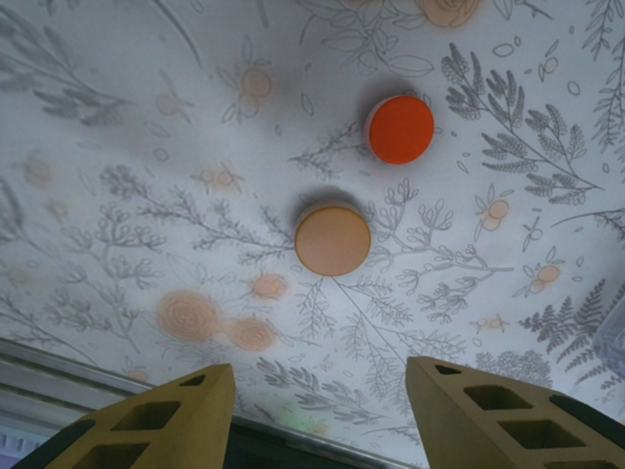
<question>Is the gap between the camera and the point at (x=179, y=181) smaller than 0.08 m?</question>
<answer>no</answer>
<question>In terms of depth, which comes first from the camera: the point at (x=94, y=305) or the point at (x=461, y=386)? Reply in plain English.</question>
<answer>Pretty sure it's the point at (x=461, y=386).</answer>
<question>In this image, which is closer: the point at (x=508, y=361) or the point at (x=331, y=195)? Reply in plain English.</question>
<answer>The point at (x=331, y=195) is closer.</answer>
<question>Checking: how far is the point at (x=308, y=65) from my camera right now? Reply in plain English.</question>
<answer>The camera is 0.122 m from the point at (x=308, y=65).</answer>
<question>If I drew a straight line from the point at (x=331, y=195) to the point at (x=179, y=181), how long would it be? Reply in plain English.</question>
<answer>Approximately 0.078 m.</answer>
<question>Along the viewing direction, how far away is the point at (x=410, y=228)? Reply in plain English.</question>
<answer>Depth: 0.153 m.</answer>
